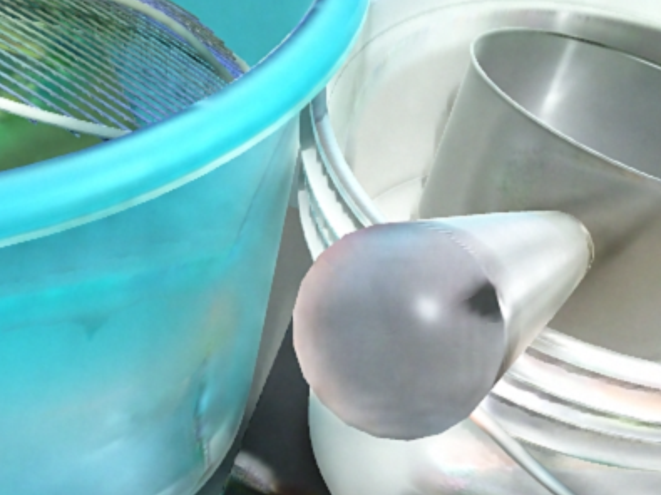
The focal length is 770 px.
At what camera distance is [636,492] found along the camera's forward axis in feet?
0.905

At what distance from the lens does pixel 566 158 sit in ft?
0.911

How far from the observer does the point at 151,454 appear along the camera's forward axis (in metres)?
0.357

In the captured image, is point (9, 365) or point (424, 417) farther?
point (9, 365)

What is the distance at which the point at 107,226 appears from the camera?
9.00 inches

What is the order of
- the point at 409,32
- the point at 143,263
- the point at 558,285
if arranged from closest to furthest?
1. the point at 558,285
2. the point at 143,263
3. the point at 409,32

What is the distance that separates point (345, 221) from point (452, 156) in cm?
8.7

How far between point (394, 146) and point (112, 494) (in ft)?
0.736

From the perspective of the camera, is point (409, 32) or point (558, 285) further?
point (409, 32)

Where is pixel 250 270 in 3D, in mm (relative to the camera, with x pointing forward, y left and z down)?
(324, 33, 10)

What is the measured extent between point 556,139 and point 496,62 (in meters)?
0.110

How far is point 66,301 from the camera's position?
24.2 centimetres

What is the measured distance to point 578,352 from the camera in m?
0.213

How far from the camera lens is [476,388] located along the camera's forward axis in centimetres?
10.3

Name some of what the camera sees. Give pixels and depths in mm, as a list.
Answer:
- steel pot [581, 201]: 280 mm

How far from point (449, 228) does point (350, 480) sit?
11.17 inches

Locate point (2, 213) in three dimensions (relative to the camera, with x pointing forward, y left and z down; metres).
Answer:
(0.187, 0.078, -0.008)

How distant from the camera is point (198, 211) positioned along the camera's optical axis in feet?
0.836
